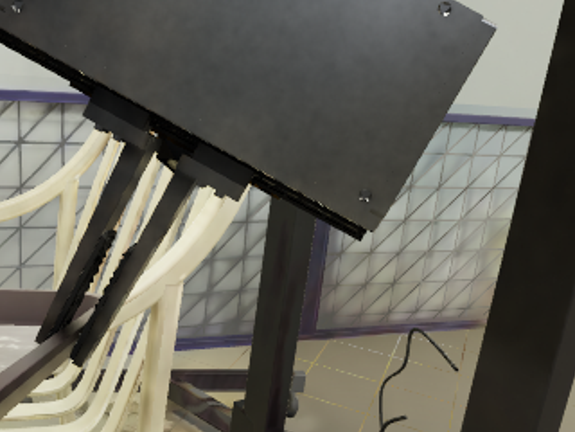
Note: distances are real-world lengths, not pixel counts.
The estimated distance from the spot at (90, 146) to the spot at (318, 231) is 41.5 inches.
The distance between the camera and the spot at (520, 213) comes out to 32.9 inches.
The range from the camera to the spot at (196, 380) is 62.3 inches.
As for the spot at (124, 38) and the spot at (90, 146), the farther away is the spot at (90, 146).
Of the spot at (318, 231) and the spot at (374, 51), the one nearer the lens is the spot at (374, 51).
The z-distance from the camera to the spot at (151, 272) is 28.0 inches.
